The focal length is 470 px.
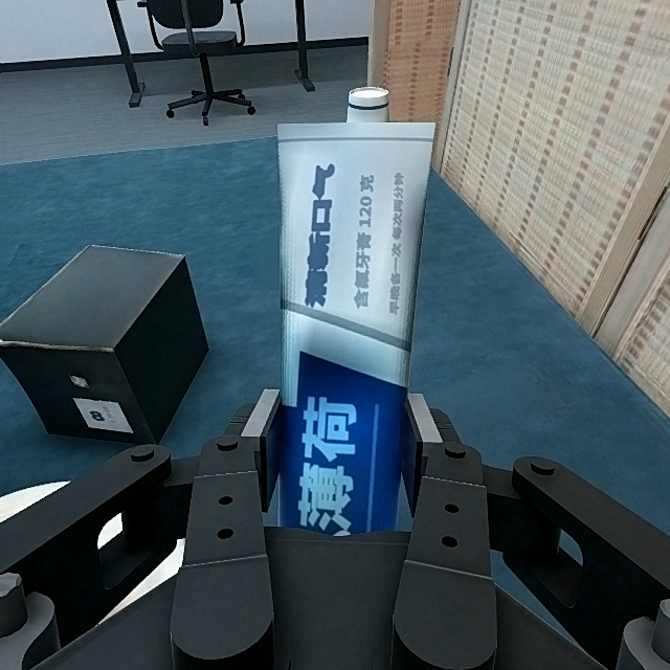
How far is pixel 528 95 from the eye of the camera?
0.526 m

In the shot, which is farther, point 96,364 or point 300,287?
point 96,364

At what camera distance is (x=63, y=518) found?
0.085m

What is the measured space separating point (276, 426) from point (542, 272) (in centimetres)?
47.3

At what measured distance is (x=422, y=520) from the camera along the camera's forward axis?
0.078 meters

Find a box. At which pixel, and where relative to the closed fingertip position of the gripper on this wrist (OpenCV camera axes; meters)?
(120, 376), offset (-0.137, -0.003, 0.143)

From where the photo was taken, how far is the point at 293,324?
0.145m

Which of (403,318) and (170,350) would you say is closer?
(403,318)

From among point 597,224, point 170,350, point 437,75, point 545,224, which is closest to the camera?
point 170,350

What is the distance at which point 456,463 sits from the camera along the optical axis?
106 millimetres

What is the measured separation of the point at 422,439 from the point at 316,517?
0.039 metres

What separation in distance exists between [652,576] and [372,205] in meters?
0.114

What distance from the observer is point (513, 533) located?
0.104 m

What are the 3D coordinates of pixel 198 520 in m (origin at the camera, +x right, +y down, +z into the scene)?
(-0.022, 0.031, 0.077)

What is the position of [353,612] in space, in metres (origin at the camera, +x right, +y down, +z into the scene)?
(0.003, 0.040, 0.067)

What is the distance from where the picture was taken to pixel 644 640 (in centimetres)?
7.1

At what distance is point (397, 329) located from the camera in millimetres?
141

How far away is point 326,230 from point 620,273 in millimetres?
363
